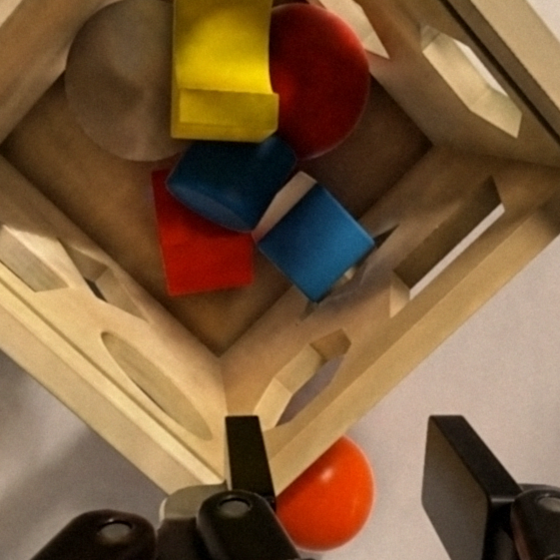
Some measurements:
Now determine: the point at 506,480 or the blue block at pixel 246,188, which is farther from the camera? the blue block at pixel 246,188
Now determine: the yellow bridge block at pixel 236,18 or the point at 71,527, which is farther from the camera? the yellow bridge block at pixel 236,18
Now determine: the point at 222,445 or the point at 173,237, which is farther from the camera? the point at 173,237
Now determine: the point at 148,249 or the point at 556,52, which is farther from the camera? the point at 148,249
